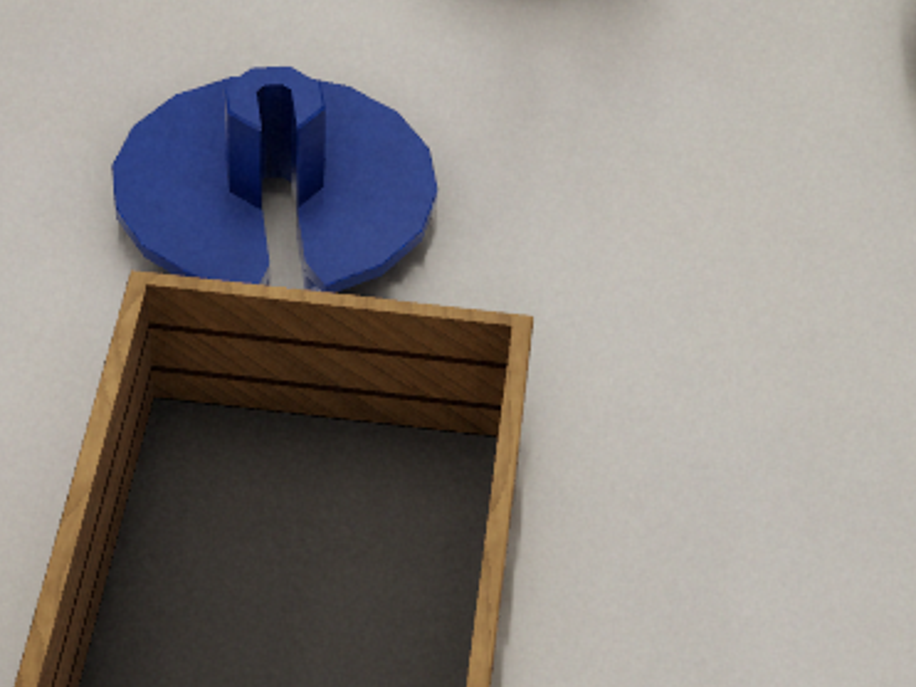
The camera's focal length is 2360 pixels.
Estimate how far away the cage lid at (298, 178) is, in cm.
52.8
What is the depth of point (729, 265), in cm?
52.7
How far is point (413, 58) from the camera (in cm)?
56.8
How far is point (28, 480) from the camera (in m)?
0.476
